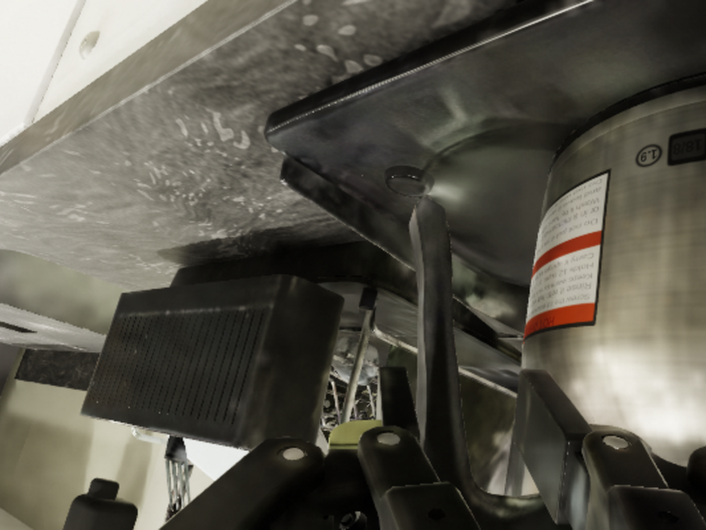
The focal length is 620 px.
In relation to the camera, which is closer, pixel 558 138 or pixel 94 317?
pixel 558 138

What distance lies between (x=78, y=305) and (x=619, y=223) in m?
1.228

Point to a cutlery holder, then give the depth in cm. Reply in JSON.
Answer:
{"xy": [247, 341], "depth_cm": 39.7}

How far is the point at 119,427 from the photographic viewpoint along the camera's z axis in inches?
57.97

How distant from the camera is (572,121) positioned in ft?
0.766

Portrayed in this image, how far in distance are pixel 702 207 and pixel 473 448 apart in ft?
1.158

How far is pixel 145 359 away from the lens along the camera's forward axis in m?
0.484

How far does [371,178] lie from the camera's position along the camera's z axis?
316 mm

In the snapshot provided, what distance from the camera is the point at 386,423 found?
0.133m

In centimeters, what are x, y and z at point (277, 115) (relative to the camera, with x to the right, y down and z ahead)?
(-3.5, -6.9, 28.9)

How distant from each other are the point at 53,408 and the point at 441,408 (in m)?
1.845

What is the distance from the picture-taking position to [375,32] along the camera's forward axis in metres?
0.230

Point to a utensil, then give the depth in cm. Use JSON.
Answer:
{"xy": [174, 453], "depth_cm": 48.9}

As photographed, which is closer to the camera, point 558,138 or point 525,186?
point 558,138

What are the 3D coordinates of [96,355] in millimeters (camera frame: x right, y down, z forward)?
(-691, 244, 1686)

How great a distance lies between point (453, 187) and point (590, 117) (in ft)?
0.287

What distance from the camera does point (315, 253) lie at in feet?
1.540

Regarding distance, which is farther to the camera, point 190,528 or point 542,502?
point 542,502

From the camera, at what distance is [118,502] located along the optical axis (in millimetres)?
1267
